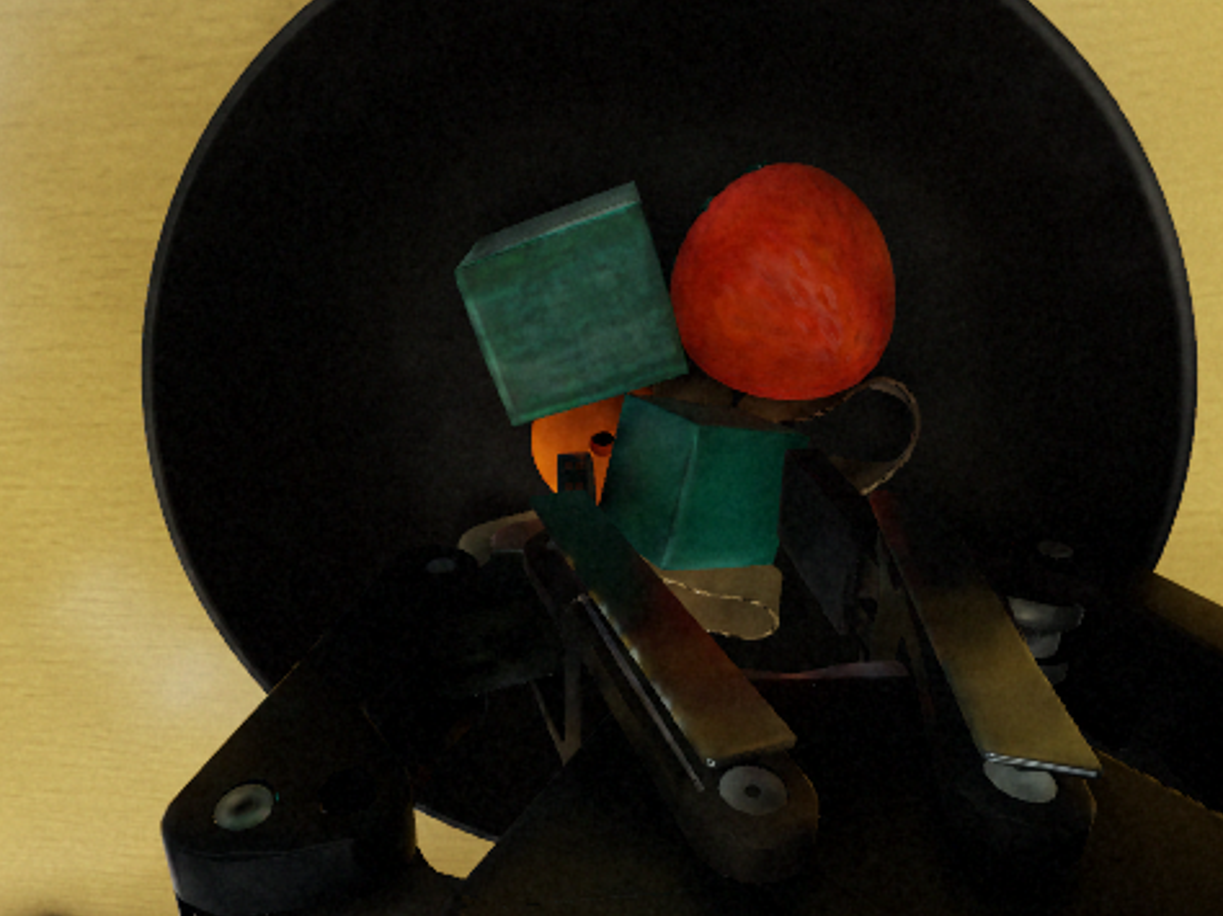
### Based on this photo, what's the distance between the red strawberry toy at (811,318) and the green block at (563,305), in centimeters?
4.7 cm

### The red strawberry toy at (811,318): how wide, in centimeters?
4.1 cm

### Set the gripper width for the green block at (563,305): how wide is it, in centimeters?
3.9 cm

